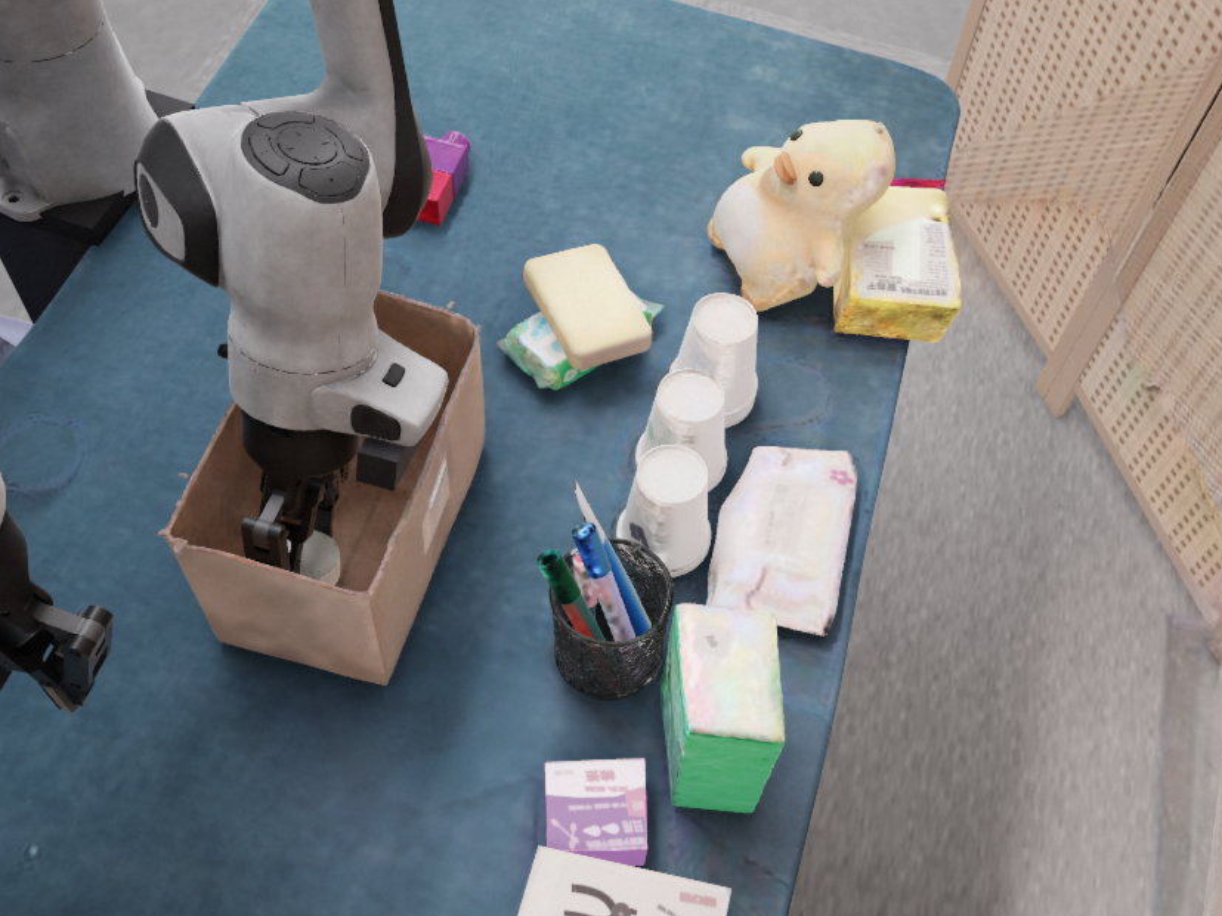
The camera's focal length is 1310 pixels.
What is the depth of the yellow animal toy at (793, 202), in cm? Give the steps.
Physical size ~ 10.8 cm
Edges: (743, 176), (850, 233)
Size in the image = sqrt((850 - 743)**2 + (233 - 176)**2) = 121 px
Distance = focal length * physical size / size in the image = 1310 * 10.8 / 121 = 116.9 cm
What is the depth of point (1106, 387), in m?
2.024
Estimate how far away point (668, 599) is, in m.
0.917
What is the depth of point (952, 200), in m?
2.280
